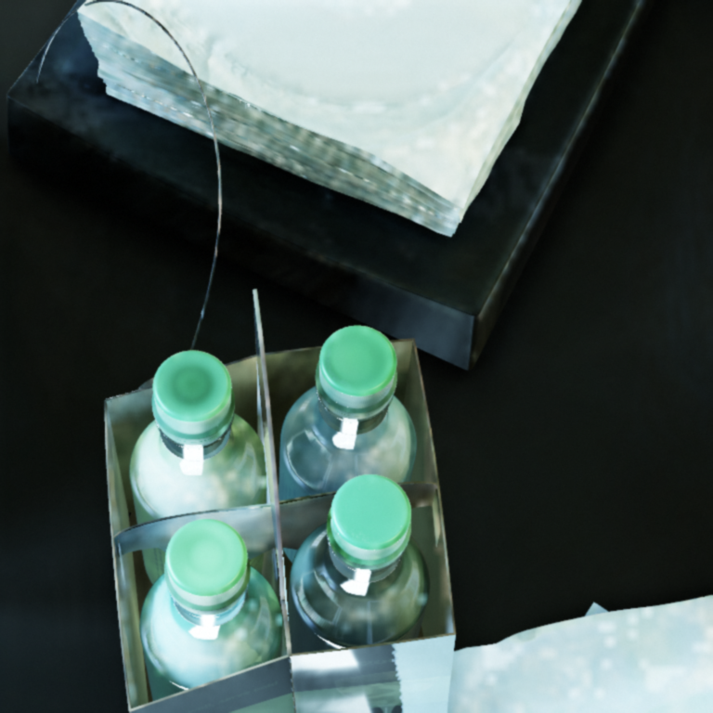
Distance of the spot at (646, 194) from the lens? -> ~82.9 centimeters
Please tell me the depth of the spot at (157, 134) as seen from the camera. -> ~78.7 centimeters
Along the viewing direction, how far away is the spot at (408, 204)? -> ~76.4 centimeters
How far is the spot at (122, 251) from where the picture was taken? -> ~80.5 centimeters
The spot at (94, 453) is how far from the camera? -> ~76.6 centimeters
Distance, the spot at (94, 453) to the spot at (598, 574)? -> ~20.7 centimeters
